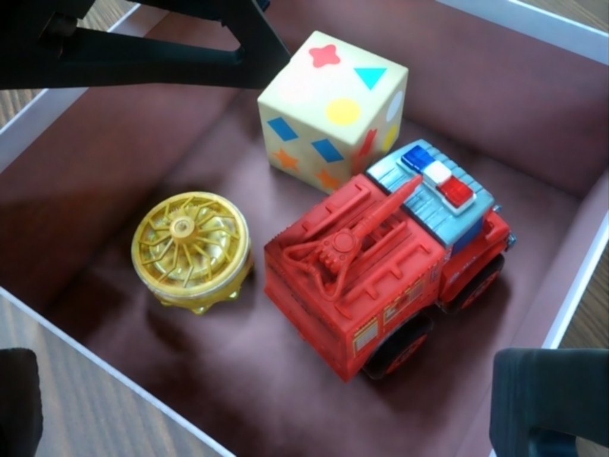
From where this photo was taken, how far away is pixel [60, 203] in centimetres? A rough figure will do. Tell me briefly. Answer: Estimated at 24 centimeters.
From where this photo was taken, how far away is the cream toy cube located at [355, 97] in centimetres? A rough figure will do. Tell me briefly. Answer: Estimated at 25 centimeters.
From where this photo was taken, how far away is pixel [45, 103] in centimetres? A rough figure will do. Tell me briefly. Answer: Estimated at 21 centimeters.
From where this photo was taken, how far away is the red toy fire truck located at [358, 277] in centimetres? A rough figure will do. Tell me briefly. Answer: Estimated at 19 centimeters.
